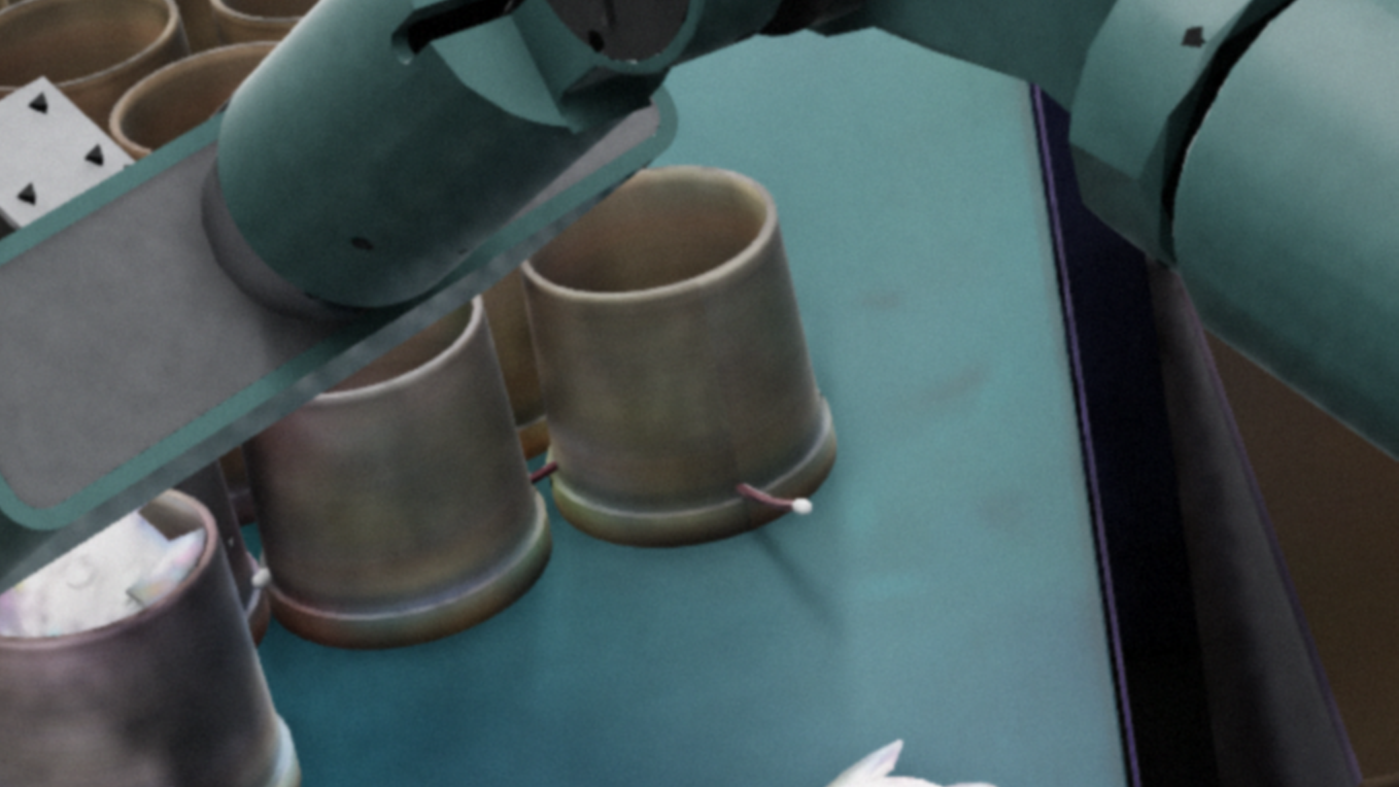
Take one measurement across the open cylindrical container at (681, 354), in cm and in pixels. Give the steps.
Real size ≈ 5.8 cm
Endpoints: (540, 386), (803, 327)
Size in the image = sqrt((803 - 540)^2 + (386 - 327)^2) = 270 px
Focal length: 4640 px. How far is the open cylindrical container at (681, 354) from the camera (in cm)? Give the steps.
Distance = focal length * real size / size in the image = 4640 * 5.8 / 270 = 99.7 cm
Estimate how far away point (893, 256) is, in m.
1.095
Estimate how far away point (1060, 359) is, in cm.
104.1
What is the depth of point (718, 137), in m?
1.163
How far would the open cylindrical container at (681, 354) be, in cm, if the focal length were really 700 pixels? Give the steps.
Distance = focal length * real size / size in the image = 700 * 5.8 / 270 = 15.0 cm
